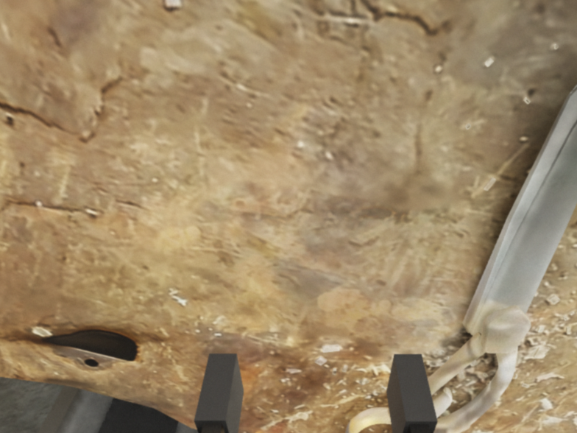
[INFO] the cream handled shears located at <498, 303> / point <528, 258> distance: 3.1 centimetres.
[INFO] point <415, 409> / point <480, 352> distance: 14.1 centimetres.
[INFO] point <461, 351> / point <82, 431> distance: 45.5 centimetres.
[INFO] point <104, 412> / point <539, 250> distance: 52.2 centimetres.
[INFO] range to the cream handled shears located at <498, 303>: 19.1 centimetres.
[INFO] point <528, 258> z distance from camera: 17.1 centimetres.
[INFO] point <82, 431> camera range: 48.4 centimetres.
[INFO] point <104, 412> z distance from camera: 51.1 centimetres.
